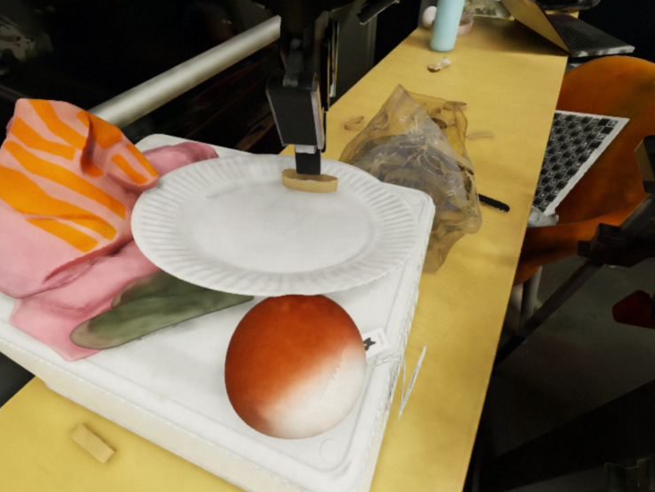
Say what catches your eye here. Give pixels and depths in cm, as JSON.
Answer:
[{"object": "white paper plate", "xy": [321, 249], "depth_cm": 25.7}, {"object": "light blue water bottle", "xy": [447, 8], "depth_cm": 90.6}, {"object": "rubber band", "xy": [322, 179], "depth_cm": 34.2}]

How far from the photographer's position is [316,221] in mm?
290

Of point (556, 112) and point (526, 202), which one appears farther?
point (556, 112)

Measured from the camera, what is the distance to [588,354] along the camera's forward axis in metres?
1.13

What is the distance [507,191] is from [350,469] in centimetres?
53.9

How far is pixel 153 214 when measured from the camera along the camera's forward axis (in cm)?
25.4

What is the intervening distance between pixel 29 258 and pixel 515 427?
3.929 feet

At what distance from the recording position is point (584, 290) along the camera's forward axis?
1.30 m

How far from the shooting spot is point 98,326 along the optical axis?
22.5cm

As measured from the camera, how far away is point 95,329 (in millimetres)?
225

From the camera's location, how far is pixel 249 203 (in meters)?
0.30

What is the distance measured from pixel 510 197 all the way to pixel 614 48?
0.77 metres

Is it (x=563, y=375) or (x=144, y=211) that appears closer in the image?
(x=144, y=211)

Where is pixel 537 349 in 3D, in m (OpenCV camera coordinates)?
(0.715, 0.353, 1.150)

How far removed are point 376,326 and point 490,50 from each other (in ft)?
3.51

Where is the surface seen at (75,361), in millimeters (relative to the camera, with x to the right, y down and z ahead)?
(-171, 78, 228)

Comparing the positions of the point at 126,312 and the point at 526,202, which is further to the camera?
the point at 526,202

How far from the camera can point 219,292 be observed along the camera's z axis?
24.9cm
